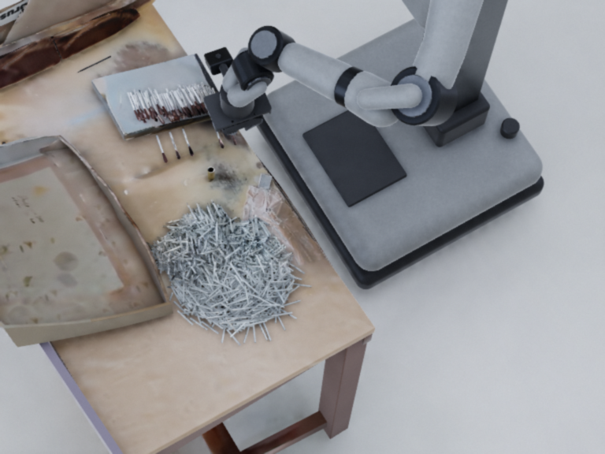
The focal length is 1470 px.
The dark brown bar at pixel <98, 31> has a depth from the camera of 2.66 meters.
Along the camera's viewing axis, the surface at <157, 91> is 2.63 meters out.
The camera is separated from the grey holder slab at pixel <156, 76> by 2.64 meters.
